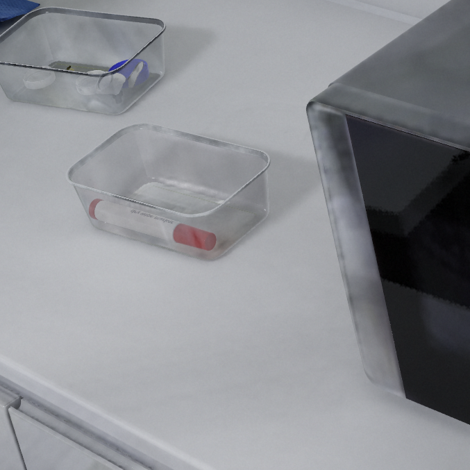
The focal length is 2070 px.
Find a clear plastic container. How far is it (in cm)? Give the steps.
Location: (155, 188)
Opposite edges: (71, 165), (267, 214)
Size in the image = √((267 − 71)² + (214 − 165)²) = 202 px
Physical size ≈ 18.1 cm
Depth = focal length × physical size ÷ size in the image = 2070 × 18.1 ÷ 202 = 185.5 cm
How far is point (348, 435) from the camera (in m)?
1.488
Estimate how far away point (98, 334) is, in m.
1.662
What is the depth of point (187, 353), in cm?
161.6
